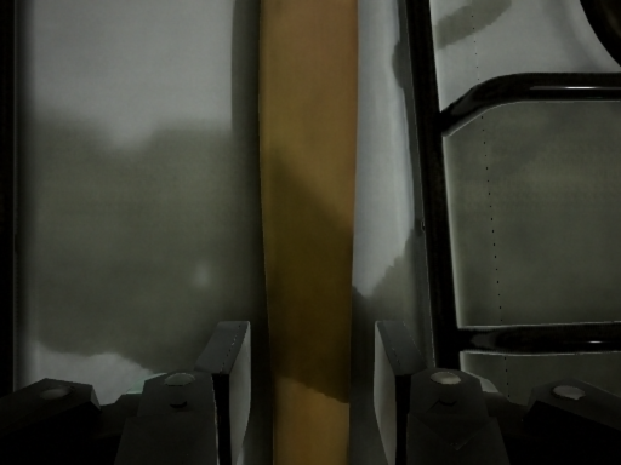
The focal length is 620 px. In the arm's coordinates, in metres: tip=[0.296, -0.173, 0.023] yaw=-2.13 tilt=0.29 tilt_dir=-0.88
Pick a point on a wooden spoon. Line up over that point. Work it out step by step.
Wooden spoon: pixel (292, 93)
Where the gripper would land: (310, 361)
Error right in the image ≈ -0.005 m
Error up in the image ≈ 0.065 m
Image right, in the arm's axes = (cos(yaw), sin(yaw)) = (cos(-2.13), sin(-2.13)) = (-0.531, -0.848)
Image up, in the arm's axes = (-sin(yaw), cos(yaw)) = (0.848, -0.531)
Move = error right · image right + error up · image up = -0.005 · (-0.531, -0.848) + 0.065 · (0.848, -0.531) = (0.058, -0.030) m
New position = tip + move = (0.296, -0.173) + (0.058, -0.030) = (0.354, -0.203) m
Length of the move = √(0.058² + (-0.030)²) = 0.065 m
Lined up already (within 0.02 m)? 0.065 ≥ 0.02, so no
